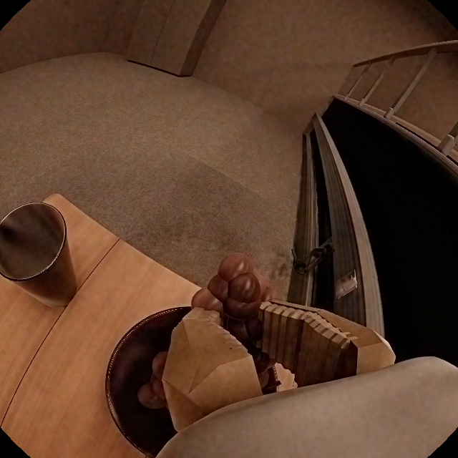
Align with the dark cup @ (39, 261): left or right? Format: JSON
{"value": "left"}
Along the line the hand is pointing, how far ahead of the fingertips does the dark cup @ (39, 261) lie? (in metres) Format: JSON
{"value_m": 0.020}
